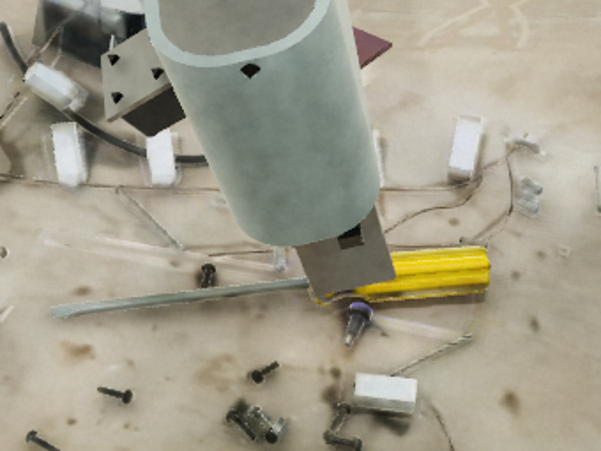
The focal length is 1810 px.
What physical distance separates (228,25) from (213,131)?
0.105ft

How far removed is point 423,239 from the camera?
724 mm

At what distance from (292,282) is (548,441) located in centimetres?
11.6

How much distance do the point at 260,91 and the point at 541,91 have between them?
341mm

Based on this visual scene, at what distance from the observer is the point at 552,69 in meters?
0.797

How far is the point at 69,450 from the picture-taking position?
2.131 ft

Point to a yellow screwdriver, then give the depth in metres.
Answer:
[412,275], 0.691 metres

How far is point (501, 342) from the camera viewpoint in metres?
0.689

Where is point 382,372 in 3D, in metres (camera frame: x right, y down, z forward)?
(0.031, 0.055, 0.677)

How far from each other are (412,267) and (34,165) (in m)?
0.164

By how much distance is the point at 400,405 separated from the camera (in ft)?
2.163

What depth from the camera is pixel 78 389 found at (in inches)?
26.30

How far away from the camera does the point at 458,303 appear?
702mm

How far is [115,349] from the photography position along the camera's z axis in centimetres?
68.2

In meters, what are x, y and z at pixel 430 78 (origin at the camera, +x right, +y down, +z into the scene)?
(0.057, -0.064, 0.790)
